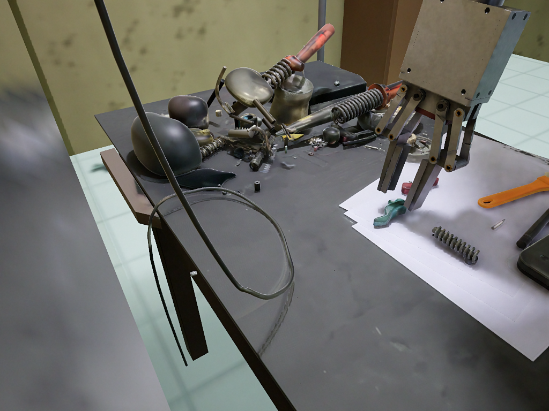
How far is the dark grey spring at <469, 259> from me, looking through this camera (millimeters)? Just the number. 408
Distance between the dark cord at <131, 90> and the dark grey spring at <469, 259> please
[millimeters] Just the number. 361
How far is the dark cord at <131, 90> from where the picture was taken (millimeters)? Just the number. 207
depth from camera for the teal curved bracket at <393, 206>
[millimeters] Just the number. 468
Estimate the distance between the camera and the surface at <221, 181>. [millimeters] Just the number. 548
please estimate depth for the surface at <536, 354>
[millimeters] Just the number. 330
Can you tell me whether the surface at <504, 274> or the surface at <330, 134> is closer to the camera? surface at <504, 274>
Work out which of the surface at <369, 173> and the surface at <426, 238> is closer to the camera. surface at <426, 238>
